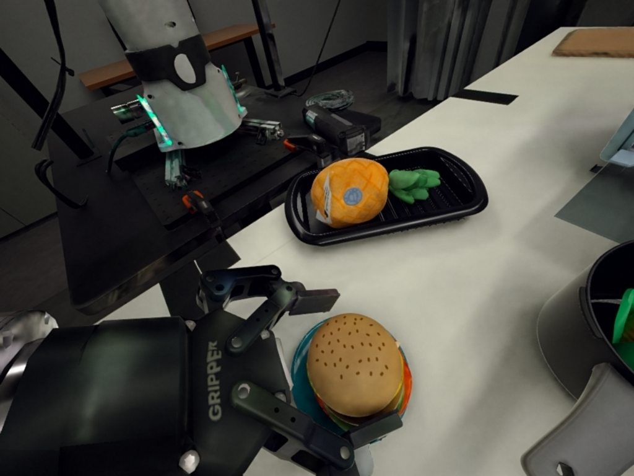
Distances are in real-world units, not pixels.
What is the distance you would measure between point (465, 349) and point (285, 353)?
16.2 centimetres

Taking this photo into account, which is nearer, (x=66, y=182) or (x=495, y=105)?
(x=495, y=105)

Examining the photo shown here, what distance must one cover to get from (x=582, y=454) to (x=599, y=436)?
0.012m

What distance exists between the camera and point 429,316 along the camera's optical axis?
24.0 cm

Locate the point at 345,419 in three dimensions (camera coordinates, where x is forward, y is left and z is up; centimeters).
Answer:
(16.5, -1.9, -12.1)

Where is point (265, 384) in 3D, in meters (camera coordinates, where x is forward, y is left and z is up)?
(0.132, 0.027, -0.078)

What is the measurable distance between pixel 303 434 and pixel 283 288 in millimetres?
89

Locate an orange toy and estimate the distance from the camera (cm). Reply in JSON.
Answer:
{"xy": [348, 188], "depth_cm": 28.2}

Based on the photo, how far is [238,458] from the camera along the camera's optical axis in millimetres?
106

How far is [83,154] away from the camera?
24.77 inches

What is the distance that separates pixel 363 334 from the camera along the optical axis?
0.171 meters

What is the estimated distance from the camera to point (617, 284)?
201 millimetres

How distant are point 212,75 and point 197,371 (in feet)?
1.512

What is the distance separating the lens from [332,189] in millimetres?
282

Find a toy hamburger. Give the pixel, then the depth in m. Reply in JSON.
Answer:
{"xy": [356, 374], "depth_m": 0.156}

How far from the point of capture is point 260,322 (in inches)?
5.98

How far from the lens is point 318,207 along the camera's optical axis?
12.01 inches

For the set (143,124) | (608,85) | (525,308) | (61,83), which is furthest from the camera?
(608,85)

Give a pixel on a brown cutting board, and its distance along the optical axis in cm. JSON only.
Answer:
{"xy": [620, 45], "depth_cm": 55.3}

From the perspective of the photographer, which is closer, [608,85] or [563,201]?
[563,201]
